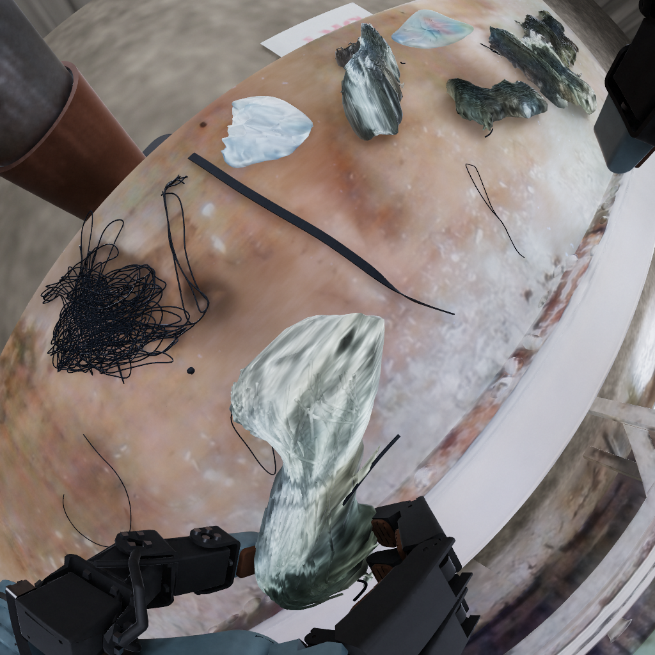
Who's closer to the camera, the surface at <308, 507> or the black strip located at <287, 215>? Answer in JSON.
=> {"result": "surface at <308, 507>"}
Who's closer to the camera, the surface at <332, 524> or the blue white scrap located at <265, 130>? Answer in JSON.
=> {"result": "surface at <332, 524>"}
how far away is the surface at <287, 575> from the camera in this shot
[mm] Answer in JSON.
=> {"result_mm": 120}
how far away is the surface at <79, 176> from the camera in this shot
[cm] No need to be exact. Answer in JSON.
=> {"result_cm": 29}
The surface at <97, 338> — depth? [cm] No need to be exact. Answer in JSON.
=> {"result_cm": 27}
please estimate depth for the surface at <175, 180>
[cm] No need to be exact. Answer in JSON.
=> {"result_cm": 28}
